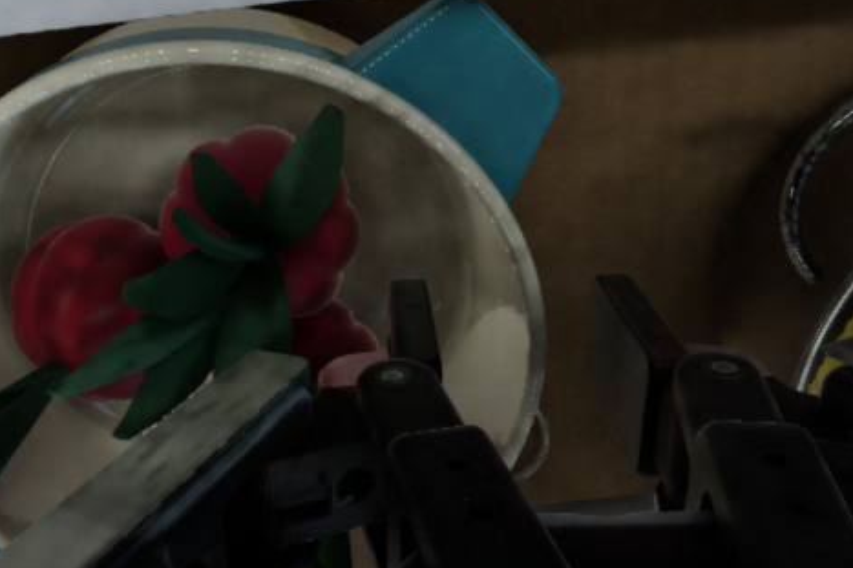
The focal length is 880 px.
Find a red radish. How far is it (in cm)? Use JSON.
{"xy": [236, 203], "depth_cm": 14.9}
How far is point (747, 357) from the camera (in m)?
0.140
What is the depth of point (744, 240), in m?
0.210
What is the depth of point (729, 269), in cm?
21.6
